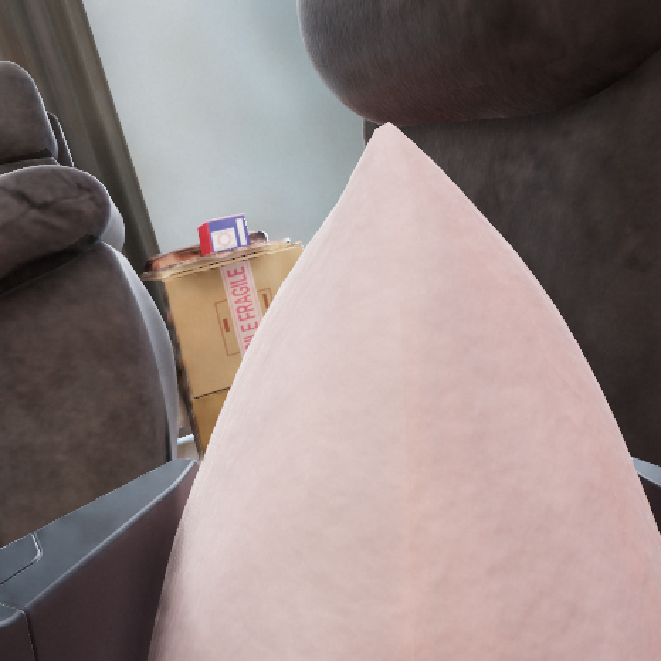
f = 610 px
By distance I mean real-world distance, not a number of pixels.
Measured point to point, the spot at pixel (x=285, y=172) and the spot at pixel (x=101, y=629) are 191.4 centimetres apart.
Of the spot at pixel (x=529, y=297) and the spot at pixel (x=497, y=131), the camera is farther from the spot at pixel (x=497, y=131).
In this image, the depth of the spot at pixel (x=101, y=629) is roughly 6.8 centimetres.
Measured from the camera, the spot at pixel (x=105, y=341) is 69.3 centimetres away.
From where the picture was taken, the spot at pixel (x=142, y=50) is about 178.1 centimetres away.
